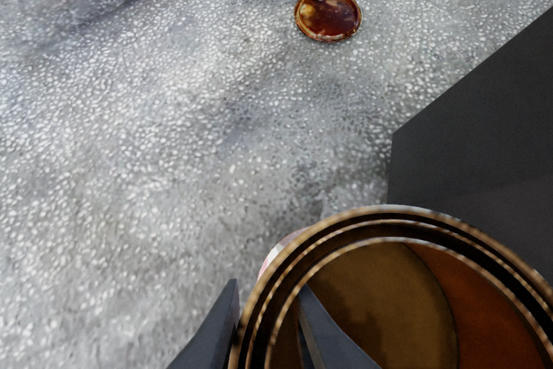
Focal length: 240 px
right of the claw: the brown stained can lid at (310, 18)? Write 1 for yes and 0 for no.
1
please estimate depth for the brown stained can lid
Use cm.
38.1 cm
Vertical misalignment, gripper frame, to the brown stained can lid: how much and which way (cm)?
up by 16.1 cm
